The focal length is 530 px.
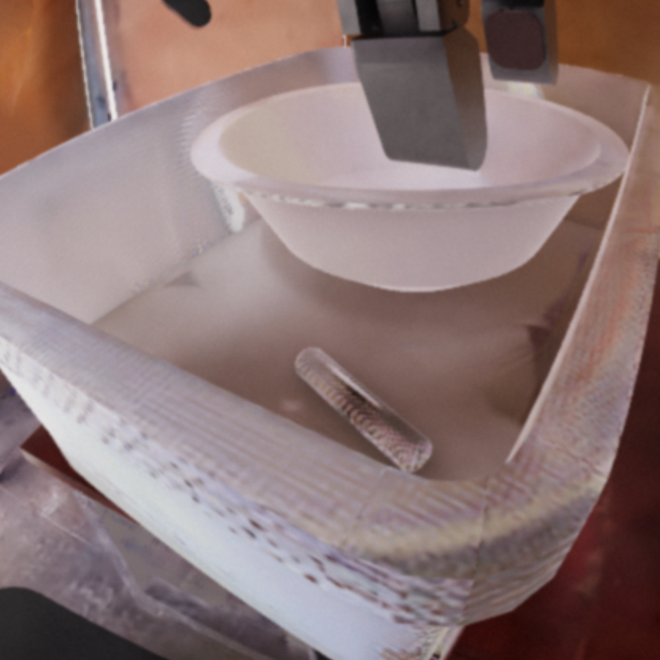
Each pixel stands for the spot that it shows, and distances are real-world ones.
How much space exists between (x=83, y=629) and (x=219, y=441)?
400mm

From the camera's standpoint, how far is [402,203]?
27.5cm

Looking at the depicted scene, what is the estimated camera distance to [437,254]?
0.337 metres

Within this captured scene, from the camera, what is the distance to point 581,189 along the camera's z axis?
28.4cm

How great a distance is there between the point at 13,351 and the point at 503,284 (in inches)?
15.04

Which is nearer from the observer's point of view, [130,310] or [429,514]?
[429,514]

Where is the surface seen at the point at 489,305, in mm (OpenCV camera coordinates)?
(129, -21, 412)

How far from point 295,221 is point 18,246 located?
0.222 meters

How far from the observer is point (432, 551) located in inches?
3.42

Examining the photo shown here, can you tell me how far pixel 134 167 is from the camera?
0.436m

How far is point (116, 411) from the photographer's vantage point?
12.3 cm

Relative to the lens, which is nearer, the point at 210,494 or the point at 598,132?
the point at 210,494

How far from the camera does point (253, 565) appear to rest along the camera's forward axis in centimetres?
23.7

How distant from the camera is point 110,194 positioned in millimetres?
422

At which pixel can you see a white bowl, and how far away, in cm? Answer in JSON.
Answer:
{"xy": [349, 203], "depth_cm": 28.1}

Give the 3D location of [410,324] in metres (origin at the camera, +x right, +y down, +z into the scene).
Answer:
(0.061, -0.005, 0.396)

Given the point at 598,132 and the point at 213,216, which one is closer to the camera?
the point at 598,132

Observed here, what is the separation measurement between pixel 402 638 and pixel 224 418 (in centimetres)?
12.5
